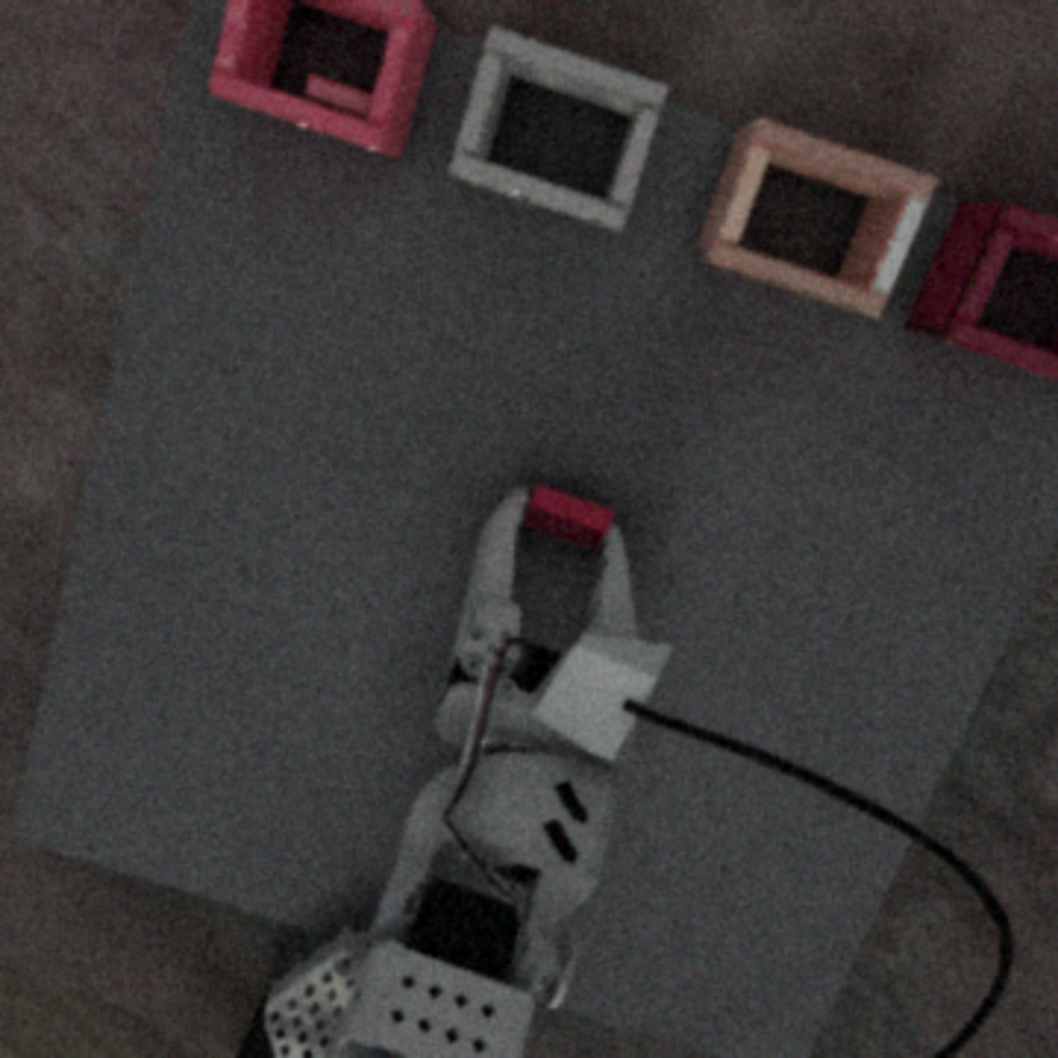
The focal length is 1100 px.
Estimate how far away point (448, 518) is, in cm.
45.2
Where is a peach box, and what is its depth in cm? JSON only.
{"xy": [891, 210], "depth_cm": 37.5}
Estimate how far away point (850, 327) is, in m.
0.422
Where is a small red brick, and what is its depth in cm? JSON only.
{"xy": [551, 518], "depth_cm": 43.0}
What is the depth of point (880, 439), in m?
0.432
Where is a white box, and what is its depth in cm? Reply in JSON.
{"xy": [630, 98], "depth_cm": 36.1}
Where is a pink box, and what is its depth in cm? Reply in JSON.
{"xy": [263, 27], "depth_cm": 38.0}
